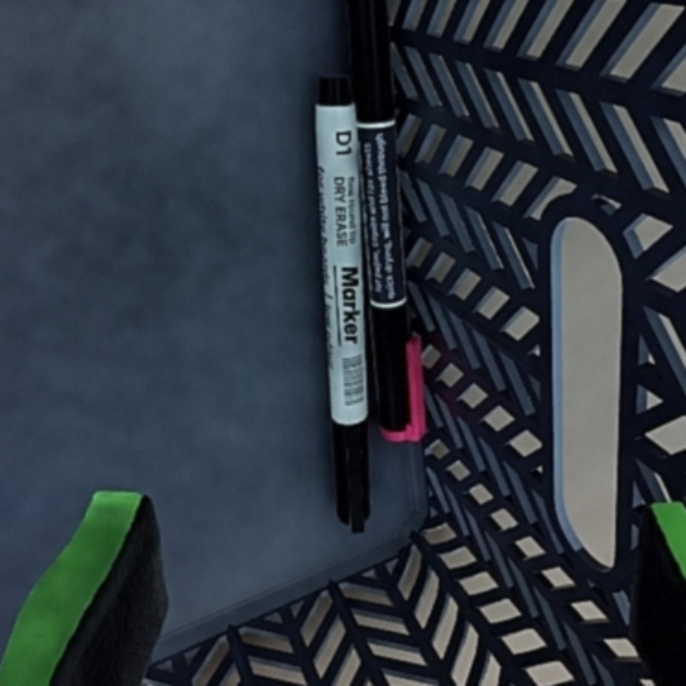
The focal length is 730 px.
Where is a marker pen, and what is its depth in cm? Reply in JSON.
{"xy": [339, 314], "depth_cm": 20.0}
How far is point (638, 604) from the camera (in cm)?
11.3
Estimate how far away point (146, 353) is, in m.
0.192
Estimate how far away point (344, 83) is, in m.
0.178
